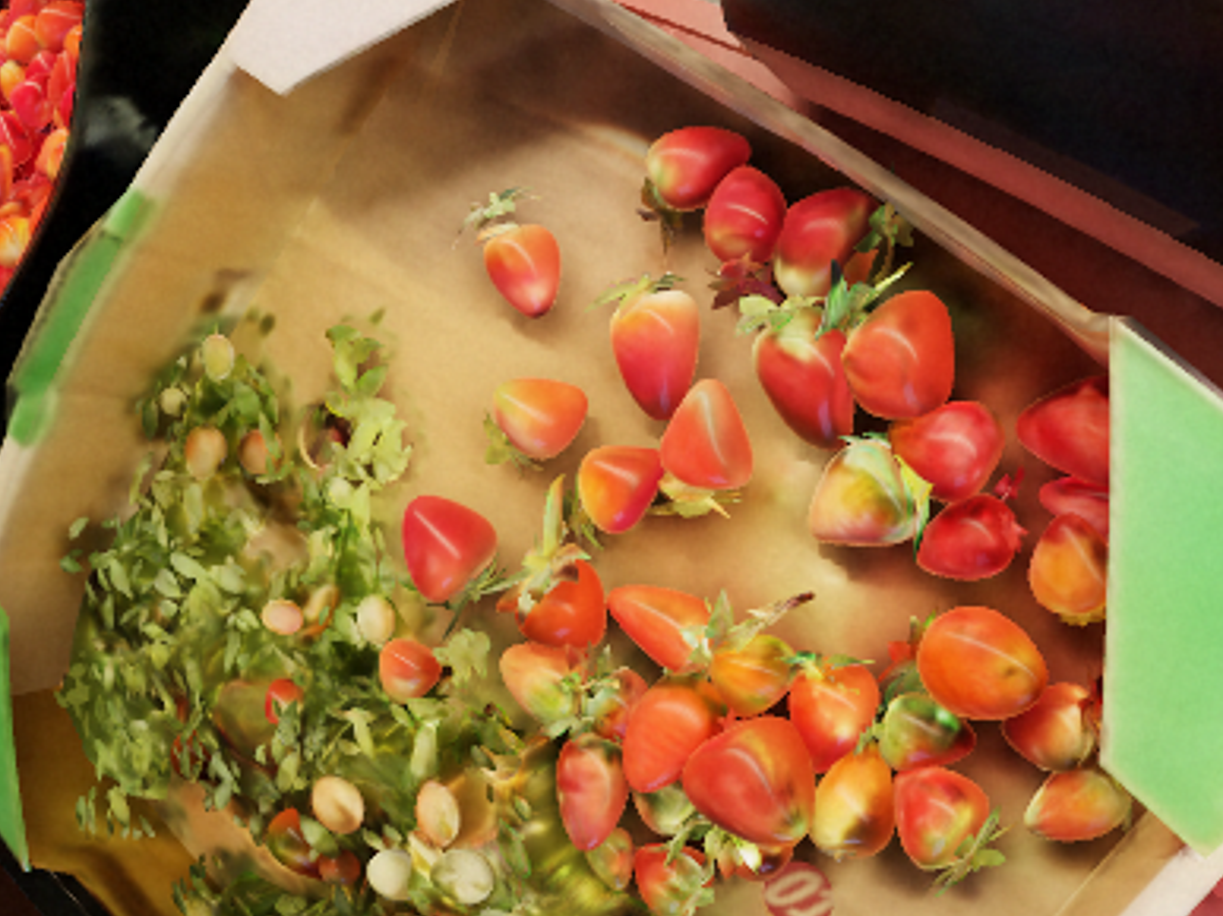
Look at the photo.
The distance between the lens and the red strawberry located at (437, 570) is 0.273 metres.
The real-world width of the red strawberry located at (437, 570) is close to 0.027 metres.
